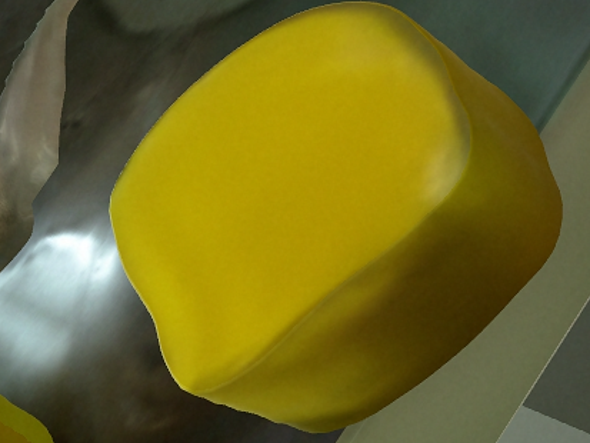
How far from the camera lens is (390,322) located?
0.374m

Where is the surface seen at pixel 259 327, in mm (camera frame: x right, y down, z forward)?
(-7, 21, 368)

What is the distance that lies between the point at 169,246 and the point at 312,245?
3.8 cm

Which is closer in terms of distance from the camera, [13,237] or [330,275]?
[330,275]

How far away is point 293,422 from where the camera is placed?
38.7cm

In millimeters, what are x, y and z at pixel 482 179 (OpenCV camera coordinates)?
(36, -8, 366)

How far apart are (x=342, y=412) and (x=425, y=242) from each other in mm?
44

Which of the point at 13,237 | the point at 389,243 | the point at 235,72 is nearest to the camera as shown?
the point at 389,243

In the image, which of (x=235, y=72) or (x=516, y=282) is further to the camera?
(x=235, y=72)

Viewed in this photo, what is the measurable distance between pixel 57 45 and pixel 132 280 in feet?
0.300

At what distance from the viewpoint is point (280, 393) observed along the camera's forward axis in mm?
373

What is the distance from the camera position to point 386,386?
1.267 ft

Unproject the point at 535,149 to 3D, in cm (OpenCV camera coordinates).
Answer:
(5.0, -1.5, 40.2)

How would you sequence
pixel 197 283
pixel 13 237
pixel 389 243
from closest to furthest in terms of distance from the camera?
pixel 389 243 < pixel 197 283 < pixel 13 237

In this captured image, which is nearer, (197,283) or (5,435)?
(197,283)

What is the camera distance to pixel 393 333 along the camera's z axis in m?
0.376

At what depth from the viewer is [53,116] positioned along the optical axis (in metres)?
0.468

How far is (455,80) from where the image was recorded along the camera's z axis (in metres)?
0.378

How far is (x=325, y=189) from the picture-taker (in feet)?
1.246

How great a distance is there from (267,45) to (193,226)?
0.046 m

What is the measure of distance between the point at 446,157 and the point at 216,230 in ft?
0.176

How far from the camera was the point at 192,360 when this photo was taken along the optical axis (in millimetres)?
374
